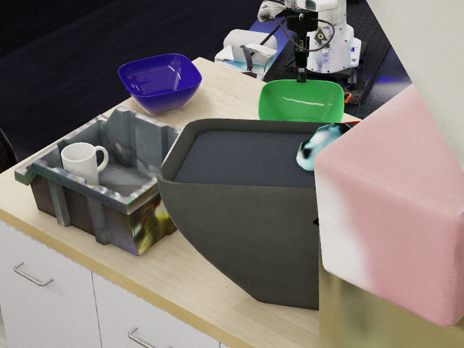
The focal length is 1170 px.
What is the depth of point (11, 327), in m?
2.952
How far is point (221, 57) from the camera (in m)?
3.358
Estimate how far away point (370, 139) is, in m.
1.882
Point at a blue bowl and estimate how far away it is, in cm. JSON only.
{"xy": [148, 75], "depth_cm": 312.9}
